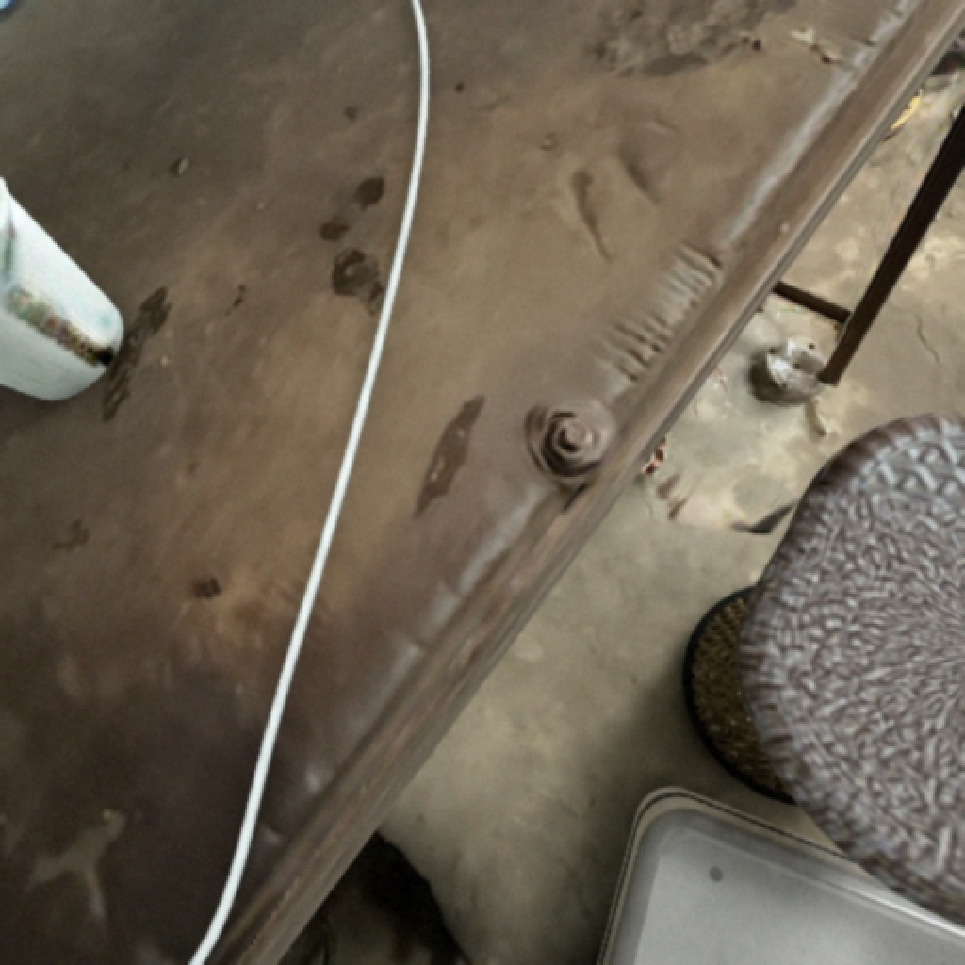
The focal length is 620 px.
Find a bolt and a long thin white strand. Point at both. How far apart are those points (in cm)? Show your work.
Bolt: at (558, 434), depth: about 14.3 cm
Long thin white strand: at (285, 681), depth: about 14.0 cm
Gap in the image plane: about 8.3 cm
Depth gap = 14.3 - 14.0 = 0.3 cm
Total distance = sqrt(gap in the image plane^2 + depth gap^2) = sqrt(8.3^2 + 0.3^2) = 8.3 cm
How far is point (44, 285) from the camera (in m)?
0.161
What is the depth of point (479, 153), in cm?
18.6
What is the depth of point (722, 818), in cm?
60.5
